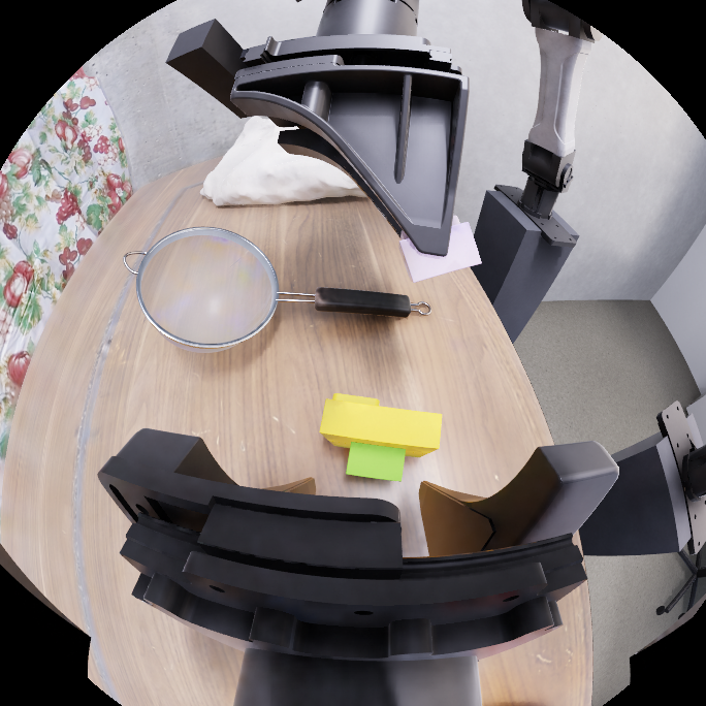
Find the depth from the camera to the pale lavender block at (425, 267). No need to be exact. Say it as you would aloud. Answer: eleven centimetres
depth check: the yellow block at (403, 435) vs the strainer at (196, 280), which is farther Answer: the strainer
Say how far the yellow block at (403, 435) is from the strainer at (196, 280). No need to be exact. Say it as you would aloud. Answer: twenty-five centimetres
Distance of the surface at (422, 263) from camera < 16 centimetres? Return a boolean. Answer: true
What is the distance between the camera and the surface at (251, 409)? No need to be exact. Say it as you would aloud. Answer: twenty-two centimetres
